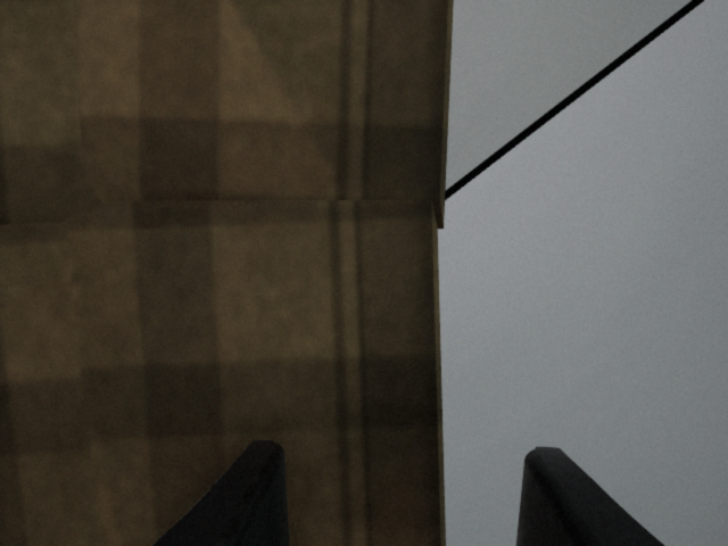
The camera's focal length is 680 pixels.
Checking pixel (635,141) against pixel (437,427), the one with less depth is pixel (437,427).
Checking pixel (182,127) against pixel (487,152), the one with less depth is pixel (182,127).
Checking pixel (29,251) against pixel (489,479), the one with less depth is pixel (29,251).
